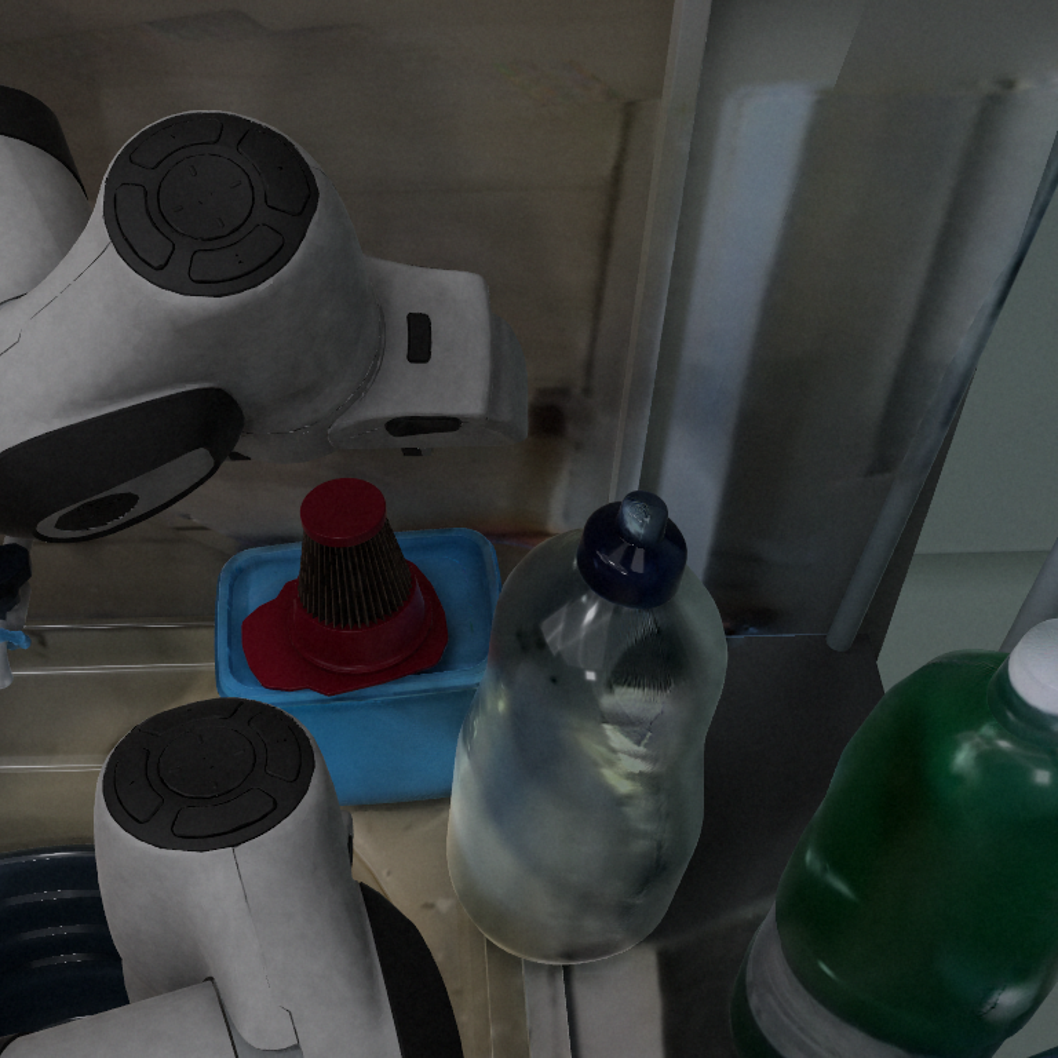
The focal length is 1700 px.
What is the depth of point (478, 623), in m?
0.997
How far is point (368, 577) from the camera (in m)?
0.941
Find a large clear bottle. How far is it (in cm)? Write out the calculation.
Pixel: (582, 788)
Endpoints: (460, 729), (703, 767)
Span in the image = √((703 − 460)² + (767 − 729)²) = 246 px
Real span ≈ 13.0 cm
Distance from the camera = focal length × real span ÷ span in the image = 1700 × 13.0 ÷ 246 = 89.8 cm
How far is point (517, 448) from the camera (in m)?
1.007
